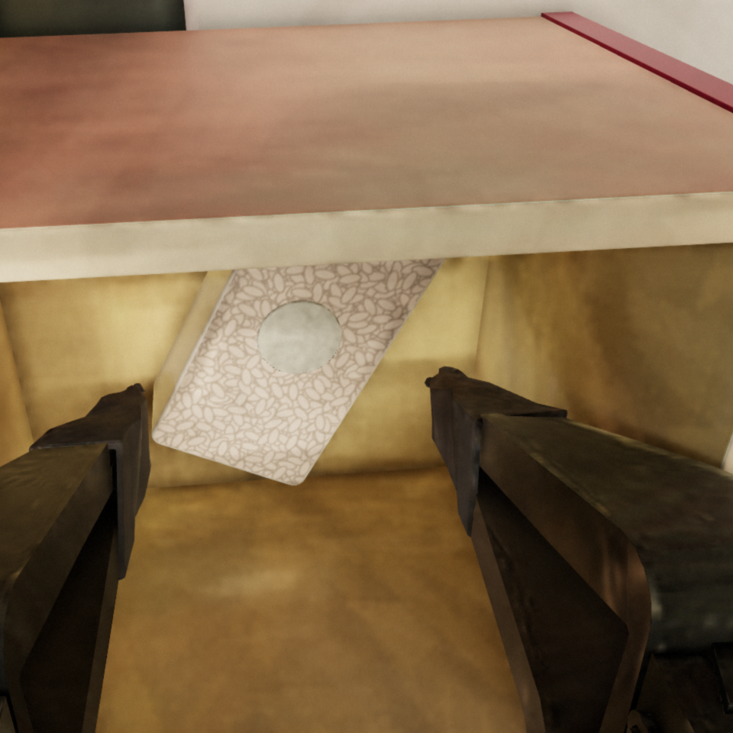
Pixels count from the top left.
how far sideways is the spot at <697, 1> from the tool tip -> 3.1 in right
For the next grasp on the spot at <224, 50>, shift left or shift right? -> left
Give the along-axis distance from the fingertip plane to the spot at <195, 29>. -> 1.5 in
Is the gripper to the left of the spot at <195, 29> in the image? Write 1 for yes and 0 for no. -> 0
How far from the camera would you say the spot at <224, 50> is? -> 5.4 in
